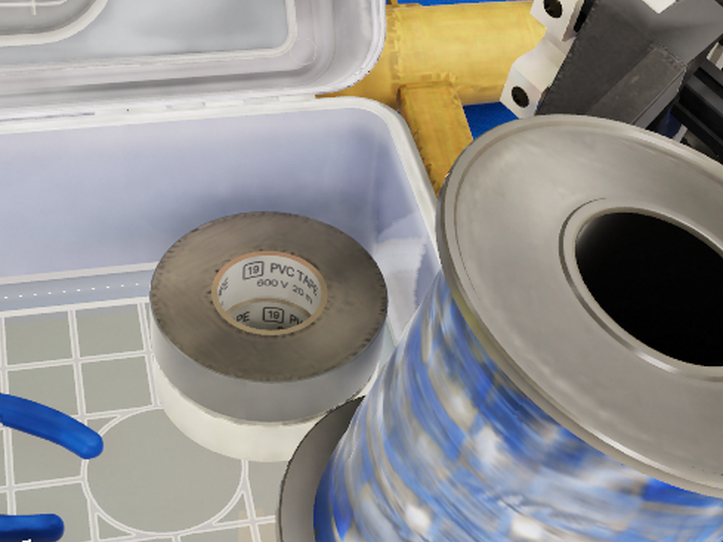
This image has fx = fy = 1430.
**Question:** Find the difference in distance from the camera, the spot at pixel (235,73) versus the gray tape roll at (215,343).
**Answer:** 104 mm.

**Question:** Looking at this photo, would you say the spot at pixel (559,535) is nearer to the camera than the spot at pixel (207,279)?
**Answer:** Yes.

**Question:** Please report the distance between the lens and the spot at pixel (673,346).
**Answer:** 257 mm.

